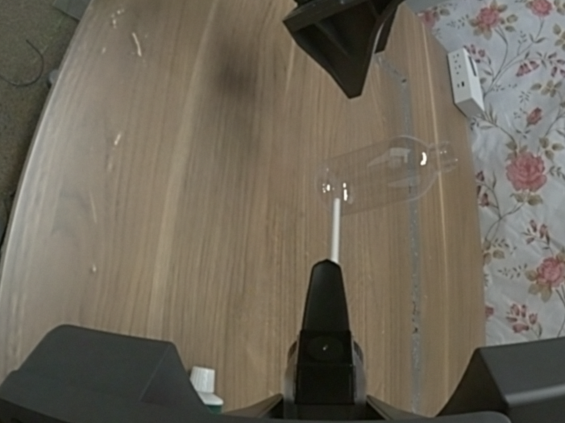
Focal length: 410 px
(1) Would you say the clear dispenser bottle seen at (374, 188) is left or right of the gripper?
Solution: Should be right.
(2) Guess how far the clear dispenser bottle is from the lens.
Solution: Looks like 36 cm.
